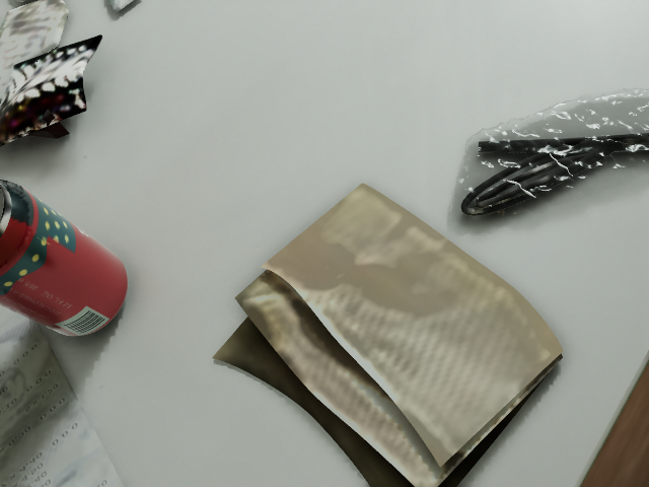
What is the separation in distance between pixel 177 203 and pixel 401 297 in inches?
7.40

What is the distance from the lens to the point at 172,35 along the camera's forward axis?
0.546 meters

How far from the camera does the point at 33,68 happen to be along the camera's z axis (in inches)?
21.61

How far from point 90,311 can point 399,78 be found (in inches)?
10.64

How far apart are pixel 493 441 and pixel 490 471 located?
1.5 cm

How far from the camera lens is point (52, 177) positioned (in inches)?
20.16

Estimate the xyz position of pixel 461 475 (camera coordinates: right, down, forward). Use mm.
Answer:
(74, 124, 336)

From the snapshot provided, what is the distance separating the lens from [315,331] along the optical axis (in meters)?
0.386

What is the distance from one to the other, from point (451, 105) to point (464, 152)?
4.1cm

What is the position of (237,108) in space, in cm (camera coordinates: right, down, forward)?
(-6.8, -10.6, 49.0)

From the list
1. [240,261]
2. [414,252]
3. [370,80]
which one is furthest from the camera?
[370,80]

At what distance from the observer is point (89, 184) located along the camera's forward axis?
0.498 m

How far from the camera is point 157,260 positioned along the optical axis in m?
0.450

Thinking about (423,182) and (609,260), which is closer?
(609,260)

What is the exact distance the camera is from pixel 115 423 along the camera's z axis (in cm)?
40.4

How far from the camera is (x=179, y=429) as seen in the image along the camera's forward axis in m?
0.391

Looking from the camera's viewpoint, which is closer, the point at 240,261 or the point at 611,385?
the point at 611,385
